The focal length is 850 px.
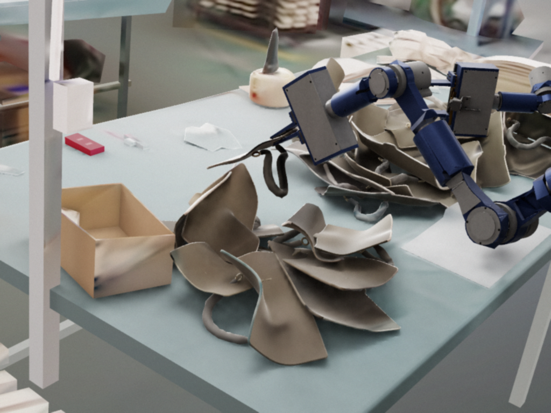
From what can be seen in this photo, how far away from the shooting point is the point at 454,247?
6.399 feet

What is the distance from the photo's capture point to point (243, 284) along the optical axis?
1582mm

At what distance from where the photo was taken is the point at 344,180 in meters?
2.142

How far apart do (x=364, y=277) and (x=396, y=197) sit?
44.0 centimetres

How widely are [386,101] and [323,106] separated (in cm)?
144.1

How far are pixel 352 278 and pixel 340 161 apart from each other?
0.656 m

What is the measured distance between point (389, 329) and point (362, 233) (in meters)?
0.356

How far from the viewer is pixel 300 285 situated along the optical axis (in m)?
1.622

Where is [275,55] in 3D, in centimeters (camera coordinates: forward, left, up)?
(268.1, 0.1, 47.4)

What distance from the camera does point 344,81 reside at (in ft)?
9.965

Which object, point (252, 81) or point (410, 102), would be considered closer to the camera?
point (410, 102)

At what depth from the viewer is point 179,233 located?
67.19 inches

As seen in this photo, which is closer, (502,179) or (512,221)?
(512,221)

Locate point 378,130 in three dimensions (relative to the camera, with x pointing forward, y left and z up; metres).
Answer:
(2.383, -0.286, 0.211)

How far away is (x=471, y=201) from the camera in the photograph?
1.297m

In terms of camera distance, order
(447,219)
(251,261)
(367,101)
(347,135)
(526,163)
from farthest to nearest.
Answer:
(526,163)
(447,219)
(251,261)
(347,135)
(367,101)

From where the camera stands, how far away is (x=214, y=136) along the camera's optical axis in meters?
2.347
